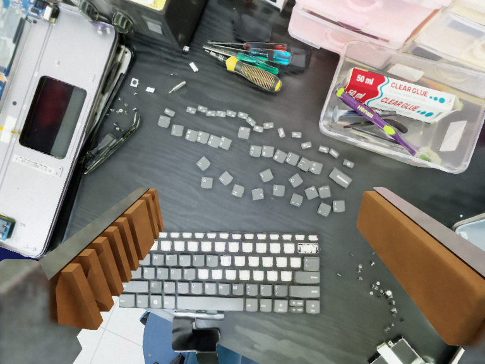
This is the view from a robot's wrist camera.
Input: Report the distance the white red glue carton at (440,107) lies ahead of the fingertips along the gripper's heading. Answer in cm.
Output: 22.0 cm
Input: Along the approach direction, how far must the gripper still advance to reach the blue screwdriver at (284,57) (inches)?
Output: 10.2 in
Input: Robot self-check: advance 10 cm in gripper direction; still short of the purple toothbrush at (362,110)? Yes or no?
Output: Yes
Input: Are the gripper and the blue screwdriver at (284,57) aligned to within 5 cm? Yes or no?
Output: No
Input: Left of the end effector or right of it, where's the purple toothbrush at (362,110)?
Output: Right
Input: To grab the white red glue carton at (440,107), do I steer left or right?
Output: Right
